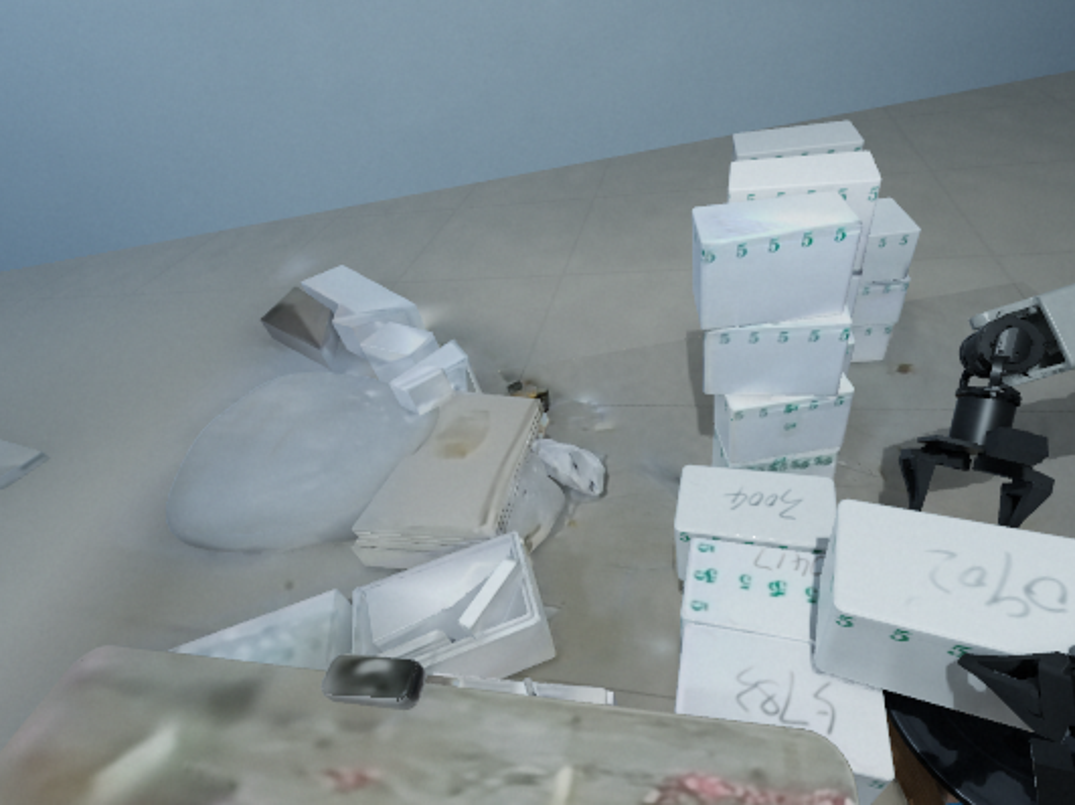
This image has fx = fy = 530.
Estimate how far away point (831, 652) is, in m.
0.614
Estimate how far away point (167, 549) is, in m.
1.481
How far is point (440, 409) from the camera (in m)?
1.496
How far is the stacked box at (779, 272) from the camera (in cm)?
91.5
